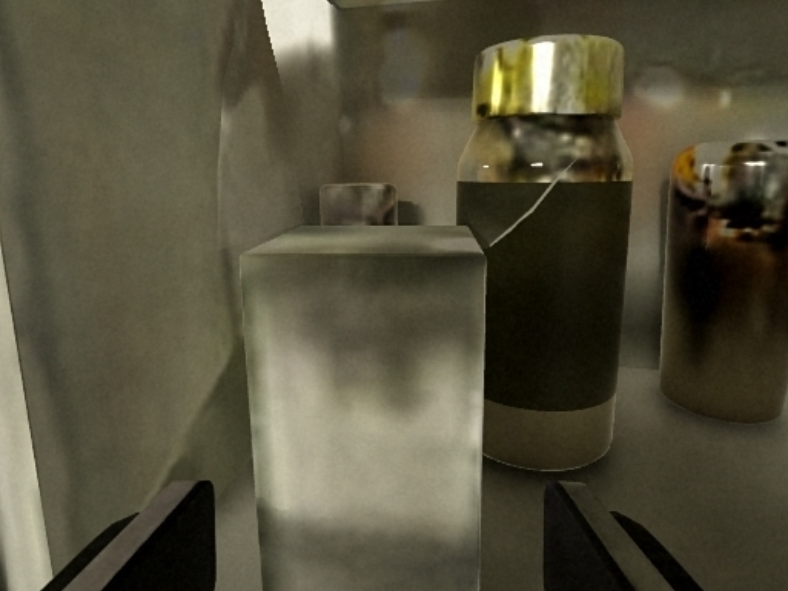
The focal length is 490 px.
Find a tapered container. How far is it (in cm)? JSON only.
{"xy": [744, 280], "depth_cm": 23.6}
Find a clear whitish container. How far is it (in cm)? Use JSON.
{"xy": [349, 376], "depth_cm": 8.1}
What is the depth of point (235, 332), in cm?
21.0
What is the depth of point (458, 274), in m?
0.077
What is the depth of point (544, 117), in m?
0.194
